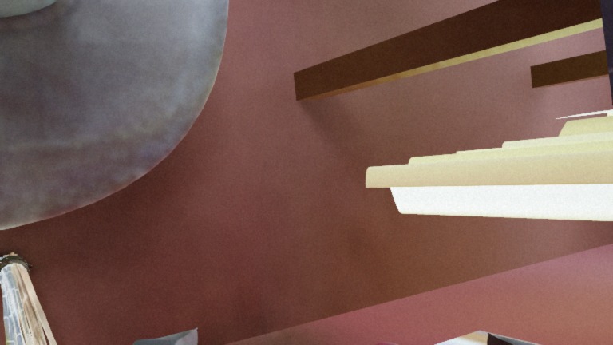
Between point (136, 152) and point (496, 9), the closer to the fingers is point (136, 152).
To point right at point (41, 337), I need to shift 24 centimeters left and 10 centimeters down.
